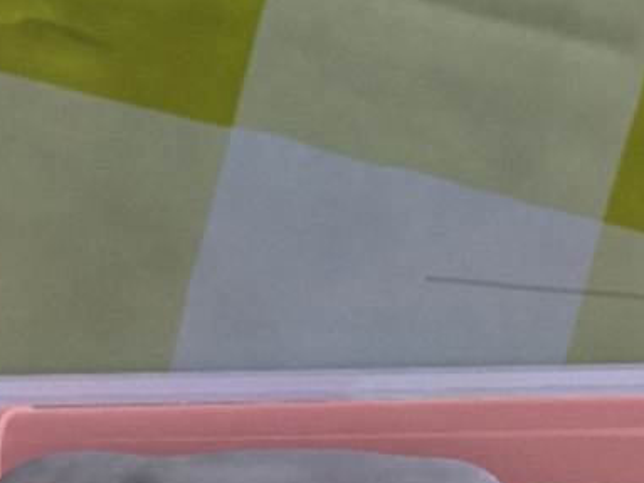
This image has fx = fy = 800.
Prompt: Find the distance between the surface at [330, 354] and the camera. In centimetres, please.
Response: Approx. 11.4 centimetres.

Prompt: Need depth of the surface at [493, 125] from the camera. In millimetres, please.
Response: Approx. 116 millimetres.

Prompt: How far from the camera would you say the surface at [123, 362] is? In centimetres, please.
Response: Approx. 11.4 centimetres.

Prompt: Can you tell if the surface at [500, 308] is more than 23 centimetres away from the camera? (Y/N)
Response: N.

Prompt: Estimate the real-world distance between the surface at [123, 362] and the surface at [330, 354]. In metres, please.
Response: Approx. 0.030 metres.

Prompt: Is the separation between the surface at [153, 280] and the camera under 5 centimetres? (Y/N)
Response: N.

